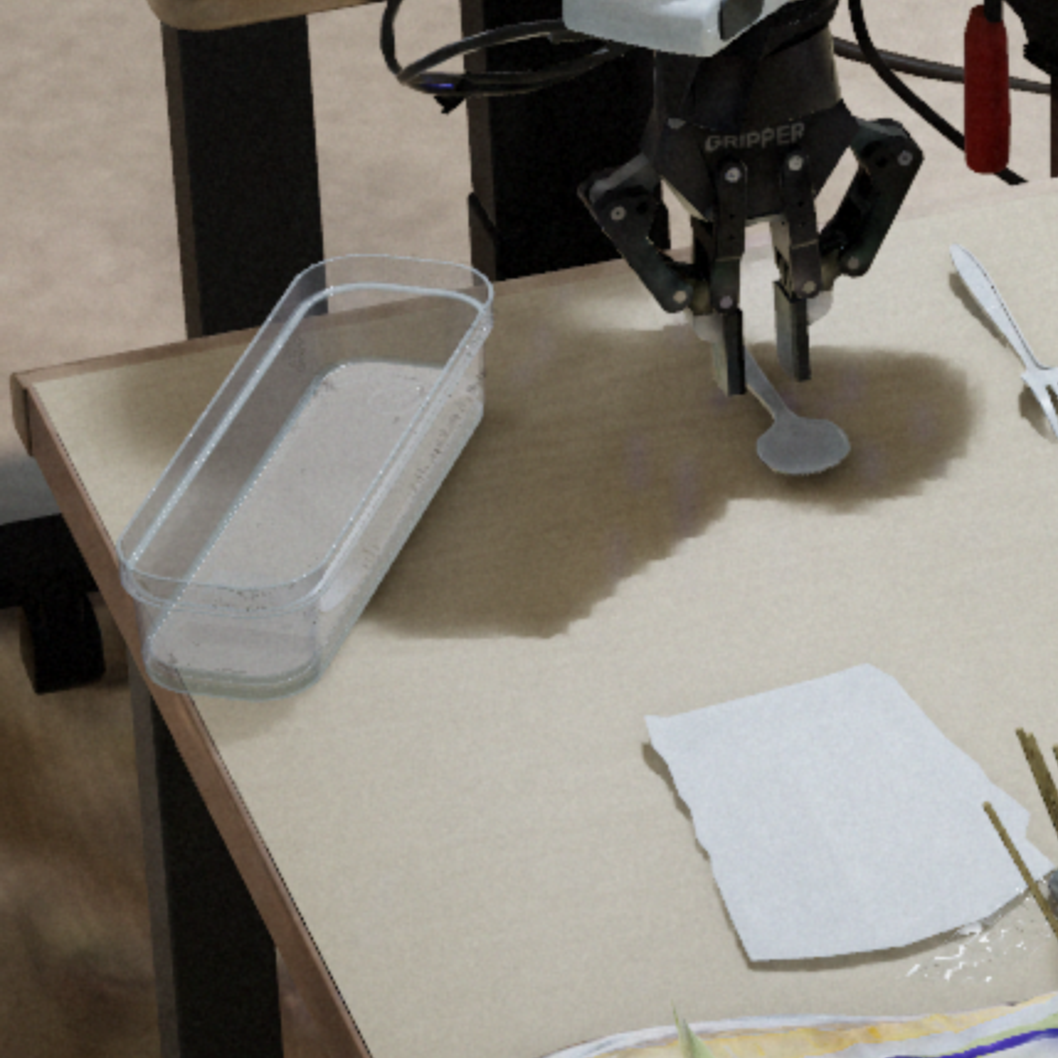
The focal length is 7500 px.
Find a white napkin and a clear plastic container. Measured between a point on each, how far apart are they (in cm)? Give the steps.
White napkin: at (869, 817), depth ~ 269.2 cm
Clear plastic container: at (220, 524), depth ~ 286.2 cm
Gap in the image plane ~ 26.9 cm
Depth gap = 286.2 - 269.2 = 17.0 cm
Straight-line distance = sqrt(gap in the image plane**2 + depth gap**2) = sqrt(26.9**2 + 17.0**2) = 31.8 cm
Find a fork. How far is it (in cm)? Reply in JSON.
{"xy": [1037, 371], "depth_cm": 296.6}
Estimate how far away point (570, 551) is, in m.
2.860
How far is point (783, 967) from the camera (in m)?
2.615
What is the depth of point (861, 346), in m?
2.991
